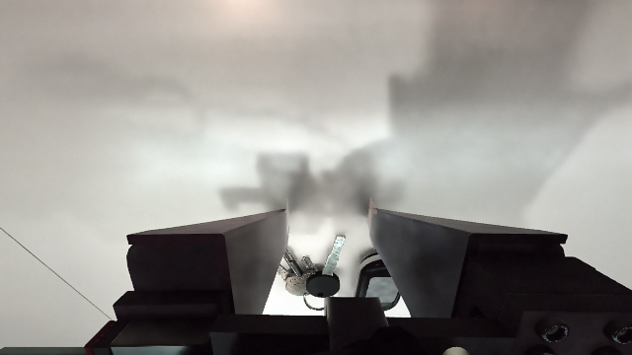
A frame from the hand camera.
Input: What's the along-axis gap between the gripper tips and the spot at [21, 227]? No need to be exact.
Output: It's 1cm.
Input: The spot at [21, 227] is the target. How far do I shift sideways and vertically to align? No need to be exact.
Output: Roughly 21cm left and 1cm down.
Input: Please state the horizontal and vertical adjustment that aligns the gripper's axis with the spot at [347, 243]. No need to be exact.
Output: Adjust 1cm right and 3cm down.
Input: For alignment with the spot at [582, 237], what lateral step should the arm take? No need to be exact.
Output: It's 17cm right.
